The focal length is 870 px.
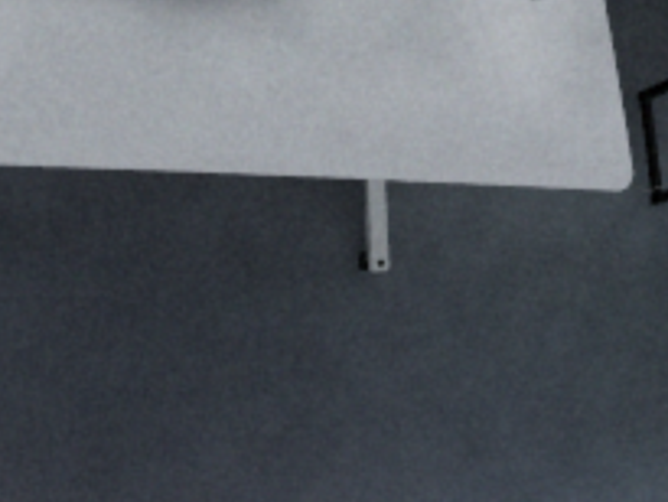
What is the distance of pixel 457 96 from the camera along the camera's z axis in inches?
46.18

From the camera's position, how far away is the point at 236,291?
1.82 m

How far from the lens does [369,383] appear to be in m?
1.91

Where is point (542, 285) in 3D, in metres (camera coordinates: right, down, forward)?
(0.524, 0.088, 2.138)

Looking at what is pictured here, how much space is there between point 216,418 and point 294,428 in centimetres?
17.3

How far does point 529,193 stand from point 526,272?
20.6 centimetres

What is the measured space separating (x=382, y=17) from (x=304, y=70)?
0.488 ft

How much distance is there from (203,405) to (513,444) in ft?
2.50

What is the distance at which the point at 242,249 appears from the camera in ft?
6.05

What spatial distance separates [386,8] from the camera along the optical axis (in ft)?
3.79

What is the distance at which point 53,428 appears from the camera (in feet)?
5.33

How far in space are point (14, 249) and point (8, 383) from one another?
0.26 meters

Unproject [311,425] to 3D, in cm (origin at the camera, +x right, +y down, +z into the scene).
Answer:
(-5.2, 37.3, 183.5)

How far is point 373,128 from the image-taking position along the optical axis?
1.11m

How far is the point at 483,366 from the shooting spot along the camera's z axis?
202.8cm

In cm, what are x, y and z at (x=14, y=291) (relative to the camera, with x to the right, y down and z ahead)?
(-63.3, 8.4, 164.0)

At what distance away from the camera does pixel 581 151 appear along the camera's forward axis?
1.24 metres
